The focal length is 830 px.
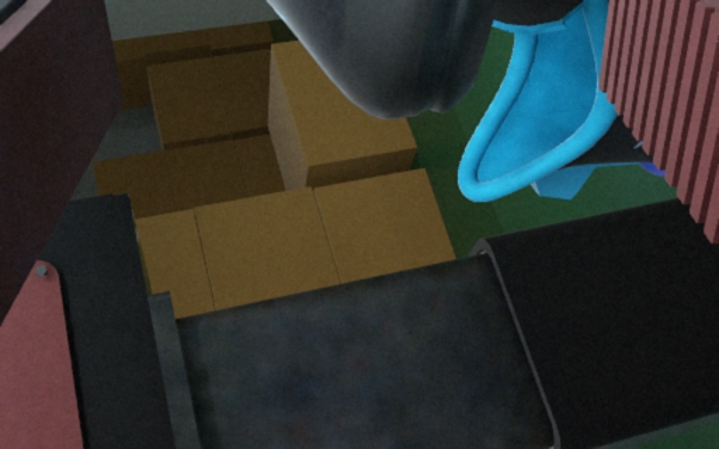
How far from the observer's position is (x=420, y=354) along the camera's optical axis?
54.2 centimetres

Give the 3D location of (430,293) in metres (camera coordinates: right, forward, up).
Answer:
(0.048, 0.561, -0.047)

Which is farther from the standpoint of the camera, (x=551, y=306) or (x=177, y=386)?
(x=551, y=306)

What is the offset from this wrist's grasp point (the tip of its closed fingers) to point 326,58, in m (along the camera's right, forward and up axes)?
(-0.006, 0.029, -0.001)

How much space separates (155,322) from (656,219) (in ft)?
1.180

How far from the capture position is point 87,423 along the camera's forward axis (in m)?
0.484

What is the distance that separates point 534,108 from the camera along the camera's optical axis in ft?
1.113

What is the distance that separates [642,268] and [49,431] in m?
0.402

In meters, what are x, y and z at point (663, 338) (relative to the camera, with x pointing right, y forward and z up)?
(0.206, 0.561, -0.078)

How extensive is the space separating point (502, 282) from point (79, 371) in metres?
0.279

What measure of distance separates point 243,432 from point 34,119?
0.441 meters

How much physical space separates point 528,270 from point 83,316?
294 mm

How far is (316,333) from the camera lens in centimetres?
53.8

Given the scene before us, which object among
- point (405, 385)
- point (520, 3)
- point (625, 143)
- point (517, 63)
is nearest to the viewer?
point (520, 3)

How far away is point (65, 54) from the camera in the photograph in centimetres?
9.8

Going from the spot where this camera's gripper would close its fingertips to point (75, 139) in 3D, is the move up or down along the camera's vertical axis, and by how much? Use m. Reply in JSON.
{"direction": "down", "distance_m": 0.022}

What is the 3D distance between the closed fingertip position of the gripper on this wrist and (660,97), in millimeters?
47

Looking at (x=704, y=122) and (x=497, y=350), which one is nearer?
(x=704, y=122)

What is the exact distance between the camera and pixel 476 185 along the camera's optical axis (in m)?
0.325

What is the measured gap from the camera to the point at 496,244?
1.888 ft

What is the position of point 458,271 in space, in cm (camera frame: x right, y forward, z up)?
(6.8, 57.2, -3.3)

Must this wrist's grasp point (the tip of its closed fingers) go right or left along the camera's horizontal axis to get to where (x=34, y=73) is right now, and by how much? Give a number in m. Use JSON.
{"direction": "left", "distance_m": 0.034}

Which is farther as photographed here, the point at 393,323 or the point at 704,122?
the point at 393,323

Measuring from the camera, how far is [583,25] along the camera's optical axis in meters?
0.337

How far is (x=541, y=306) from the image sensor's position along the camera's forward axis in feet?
1.834

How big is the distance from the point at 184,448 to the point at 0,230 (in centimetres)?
43.1

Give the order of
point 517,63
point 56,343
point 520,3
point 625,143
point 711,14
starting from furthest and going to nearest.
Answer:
point 56,343
point 517,63
point 625,143
point 520,3
point 711,14
